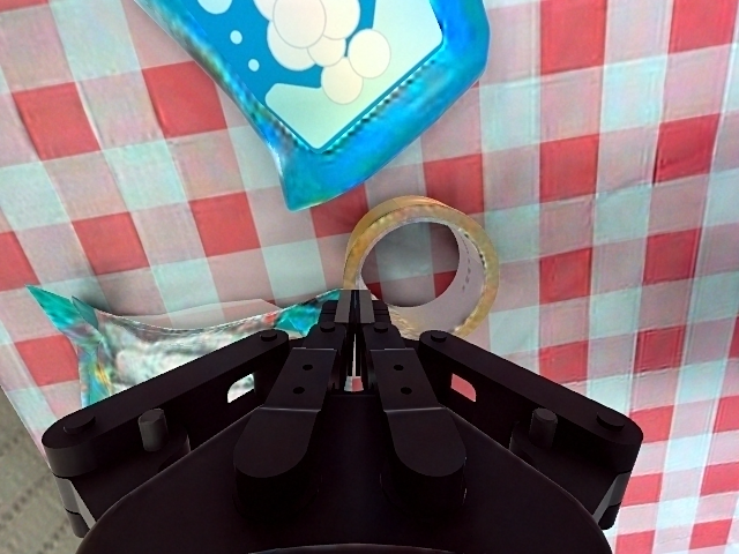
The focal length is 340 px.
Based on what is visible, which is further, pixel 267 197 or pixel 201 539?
pixel 267 197

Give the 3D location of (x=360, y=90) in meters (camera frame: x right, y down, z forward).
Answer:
(-0.004, -0.095, 0.175)

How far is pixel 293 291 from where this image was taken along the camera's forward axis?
0.26m

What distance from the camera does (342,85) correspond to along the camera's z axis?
0.17 meters

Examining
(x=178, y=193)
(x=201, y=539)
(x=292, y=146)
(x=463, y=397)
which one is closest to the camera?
(x=201, y=539)

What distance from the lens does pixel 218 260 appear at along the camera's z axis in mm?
248

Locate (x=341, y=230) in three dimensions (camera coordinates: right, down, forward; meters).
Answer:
(-0.020, -0.033, 0.244)

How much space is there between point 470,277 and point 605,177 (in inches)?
4.75

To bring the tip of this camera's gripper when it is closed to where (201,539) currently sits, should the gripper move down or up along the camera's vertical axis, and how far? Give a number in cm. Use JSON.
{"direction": "down", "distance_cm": 2.2}

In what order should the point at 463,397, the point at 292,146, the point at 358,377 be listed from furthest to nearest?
the point at 358,377
the point at 292,146
the point at 463,397

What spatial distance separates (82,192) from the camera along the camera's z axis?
22.9cm

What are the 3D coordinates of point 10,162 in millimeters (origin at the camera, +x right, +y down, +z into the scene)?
(-232, -74, 222)

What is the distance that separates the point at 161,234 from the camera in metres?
0.24

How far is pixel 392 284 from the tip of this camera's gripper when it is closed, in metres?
0.11

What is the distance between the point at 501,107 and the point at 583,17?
6.7 centimetres

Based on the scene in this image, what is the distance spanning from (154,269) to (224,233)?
0.06 meters

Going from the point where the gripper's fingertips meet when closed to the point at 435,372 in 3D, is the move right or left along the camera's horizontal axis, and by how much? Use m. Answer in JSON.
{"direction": "right", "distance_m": 0.027}

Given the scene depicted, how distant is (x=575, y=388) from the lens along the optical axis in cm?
29.6

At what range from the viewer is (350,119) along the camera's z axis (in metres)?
0.18

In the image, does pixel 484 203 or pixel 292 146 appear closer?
pixel 292 146

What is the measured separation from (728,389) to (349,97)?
15.71 inches

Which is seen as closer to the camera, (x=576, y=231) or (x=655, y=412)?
(x=576, y=231)

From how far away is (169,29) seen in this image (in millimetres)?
170

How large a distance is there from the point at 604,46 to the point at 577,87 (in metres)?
0.03

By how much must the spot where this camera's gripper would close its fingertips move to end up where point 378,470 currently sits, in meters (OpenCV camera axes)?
(0.008, 0.018, -0.090)

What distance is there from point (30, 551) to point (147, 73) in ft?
1.78

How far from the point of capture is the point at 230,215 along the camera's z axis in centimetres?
23.8
